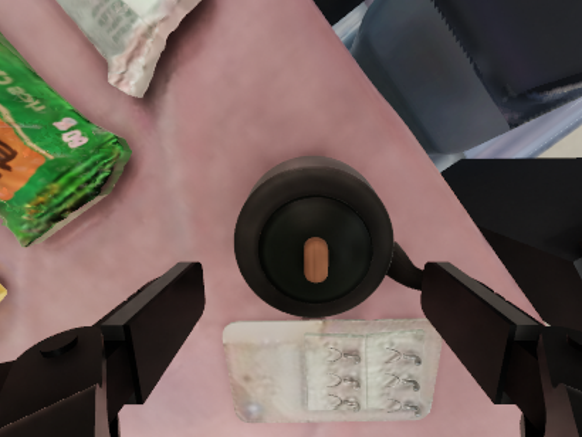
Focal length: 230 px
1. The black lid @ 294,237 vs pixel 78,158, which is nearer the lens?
the black lid @ 294,237
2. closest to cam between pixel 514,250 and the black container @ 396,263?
the black container @ 396,263
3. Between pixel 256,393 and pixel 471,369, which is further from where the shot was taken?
pixel 256,393
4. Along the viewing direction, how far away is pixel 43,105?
about 157 millimetres
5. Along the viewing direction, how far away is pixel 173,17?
about 140 millimetres
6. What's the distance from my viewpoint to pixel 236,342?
about 205 millimetres
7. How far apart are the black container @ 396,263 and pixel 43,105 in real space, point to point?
about 241 millimetres
